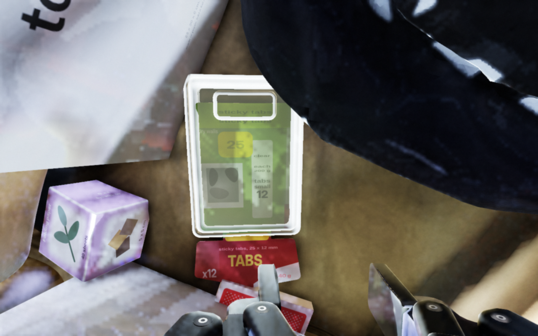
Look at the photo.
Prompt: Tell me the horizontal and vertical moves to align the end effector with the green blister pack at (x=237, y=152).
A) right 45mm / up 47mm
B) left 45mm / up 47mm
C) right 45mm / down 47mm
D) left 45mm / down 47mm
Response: B

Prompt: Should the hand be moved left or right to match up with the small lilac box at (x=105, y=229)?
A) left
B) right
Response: A

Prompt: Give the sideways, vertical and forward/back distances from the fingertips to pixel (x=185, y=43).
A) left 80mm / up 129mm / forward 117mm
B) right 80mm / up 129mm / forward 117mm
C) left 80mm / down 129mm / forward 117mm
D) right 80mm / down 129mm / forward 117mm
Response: A

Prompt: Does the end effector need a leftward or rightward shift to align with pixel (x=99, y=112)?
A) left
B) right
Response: A

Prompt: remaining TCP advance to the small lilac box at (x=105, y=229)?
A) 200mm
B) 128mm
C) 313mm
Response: B

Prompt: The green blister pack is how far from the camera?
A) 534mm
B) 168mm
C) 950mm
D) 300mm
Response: D

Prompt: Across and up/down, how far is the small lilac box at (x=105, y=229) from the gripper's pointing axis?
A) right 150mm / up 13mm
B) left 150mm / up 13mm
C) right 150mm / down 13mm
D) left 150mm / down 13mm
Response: D

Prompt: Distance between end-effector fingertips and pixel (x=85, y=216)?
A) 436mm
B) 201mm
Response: B

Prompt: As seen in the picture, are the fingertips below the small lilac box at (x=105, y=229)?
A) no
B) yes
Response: B

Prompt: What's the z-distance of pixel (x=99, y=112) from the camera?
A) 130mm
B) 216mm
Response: B

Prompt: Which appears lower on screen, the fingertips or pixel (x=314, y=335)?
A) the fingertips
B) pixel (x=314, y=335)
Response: B

